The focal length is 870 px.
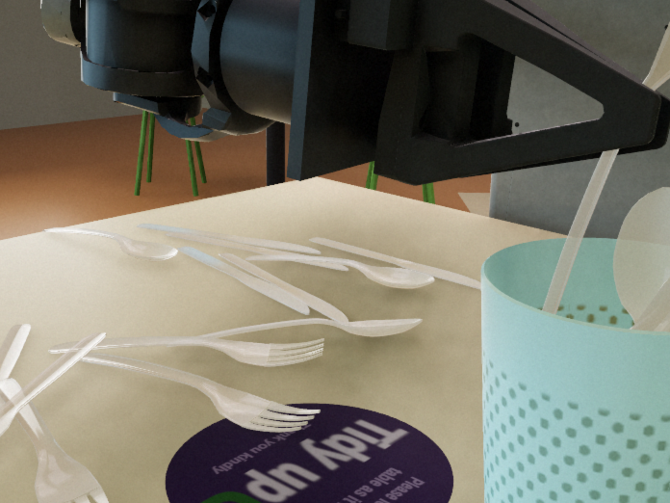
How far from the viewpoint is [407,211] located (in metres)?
0.786

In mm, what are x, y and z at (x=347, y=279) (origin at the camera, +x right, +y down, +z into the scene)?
(8, 20, 607)

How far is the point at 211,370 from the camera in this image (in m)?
0.466

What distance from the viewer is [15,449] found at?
0.387 meters

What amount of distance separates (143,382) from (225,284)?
15.1 cm

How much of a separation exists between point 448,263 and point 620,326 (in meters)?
0.322

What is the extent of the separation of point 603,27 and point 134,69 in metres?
0.476

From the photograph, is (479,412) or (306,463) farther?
(479,412)

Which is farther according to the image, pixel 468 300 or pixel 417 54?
pixel 468 300

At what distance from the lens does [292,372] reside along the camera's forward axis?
0.465 meters

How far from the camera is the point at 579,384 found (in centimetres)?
24.7

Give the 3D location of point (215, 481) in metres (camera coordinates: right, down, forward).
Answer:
(-0.050, 0.095, 0.364)

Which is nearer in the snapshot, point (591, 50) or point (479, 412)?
point (591, 50)

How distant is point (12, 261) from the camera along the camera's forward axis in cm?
63.6

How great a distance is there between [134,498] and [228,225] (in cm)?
40.3

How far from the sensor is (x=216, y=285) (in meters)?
0.593

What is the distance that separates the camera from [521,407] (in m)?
0.264
